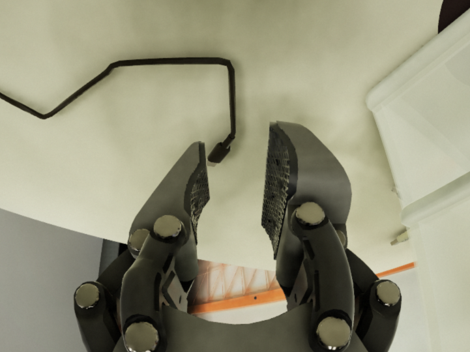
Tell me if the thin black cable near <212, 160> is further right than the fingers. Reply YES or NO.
NO

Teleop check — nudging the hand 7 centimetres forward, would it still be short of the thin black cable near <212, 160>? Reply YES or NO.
NO

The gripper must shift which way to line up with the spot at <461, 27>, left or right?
right

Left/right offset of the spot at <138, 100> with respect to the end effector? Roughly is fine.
left 5 centimetres

